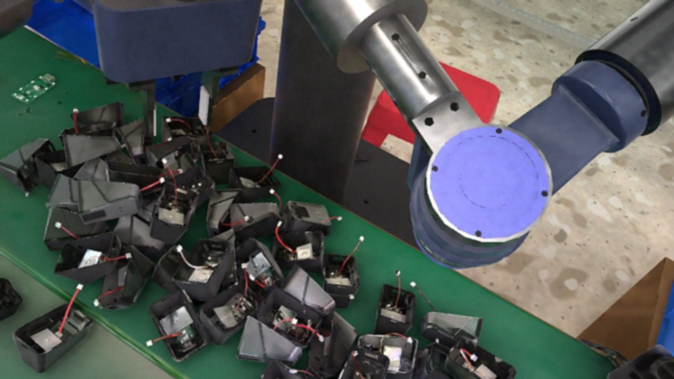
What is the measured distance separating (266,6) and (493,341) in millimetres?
2090

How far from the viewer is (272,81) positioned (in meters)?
2.062

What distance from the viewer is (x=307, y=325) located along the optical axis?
0.588 metres

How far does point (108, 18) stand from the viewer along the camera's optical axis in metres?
0.467

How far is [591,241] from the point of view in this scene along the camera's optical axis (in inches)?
70.42

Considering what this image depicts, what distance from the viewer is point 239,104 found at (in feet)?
4.822

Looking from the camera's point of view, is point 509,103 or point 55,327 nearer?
point 55,327

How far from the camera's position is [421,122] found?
33.3 cm

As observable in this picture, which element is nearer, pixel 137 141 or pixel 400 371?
pixel 400 371

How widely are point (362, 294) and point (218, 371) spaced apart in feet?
0.617

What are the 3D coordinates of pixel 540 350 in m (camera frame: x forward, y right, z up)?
(0.632, 0.239, -0.190)

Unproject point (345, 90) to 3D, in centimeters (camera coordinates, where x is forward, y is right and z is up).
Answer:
(80.0, 1.2, 14.7)

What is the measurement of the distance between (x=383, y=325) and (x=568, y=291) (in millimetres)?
1246

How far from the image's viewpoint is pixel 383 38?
33.7 centimetres

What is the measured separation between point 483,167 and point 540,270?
4.855 ft

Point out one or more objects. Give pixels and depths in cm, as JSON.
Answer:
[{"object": "dark grey housing", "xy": [274, 345], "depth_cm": 54.1}, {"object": "black housing", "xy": [46, 350], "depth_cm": 52.6}, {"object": "green circuit board", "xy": [26, 91], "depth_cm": 76.5}]

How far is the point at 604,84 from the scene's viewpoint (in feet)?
1.198

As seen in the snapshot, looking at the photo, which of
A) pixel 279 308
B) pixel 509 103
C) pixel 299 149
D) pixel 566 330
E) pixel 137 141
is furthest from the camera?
pixel 509 103
